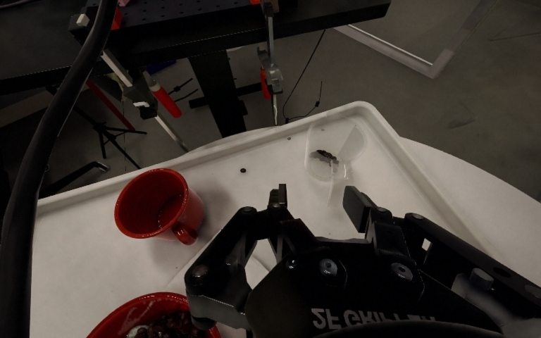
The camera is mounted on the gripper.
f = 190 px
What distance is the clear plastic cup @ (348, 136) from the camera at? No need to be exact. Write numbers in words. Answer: thirty centimetres
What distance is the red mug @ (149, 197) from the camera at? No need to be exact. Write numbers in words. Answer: twenty-eight centimetres
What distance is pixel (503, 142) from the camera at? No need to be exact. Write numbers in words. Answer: one hundred eighteen centimetres
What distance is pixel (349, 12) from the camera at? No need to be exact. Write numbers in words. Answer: twenty-seven centimetres
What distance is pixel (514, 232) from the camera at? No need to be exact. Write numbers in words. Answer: twenty-eight centimetres
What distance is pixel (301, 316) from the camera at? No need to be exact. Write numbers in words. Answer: six centimetres
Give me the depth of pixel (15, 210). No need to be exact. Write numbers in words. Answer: five centimetres
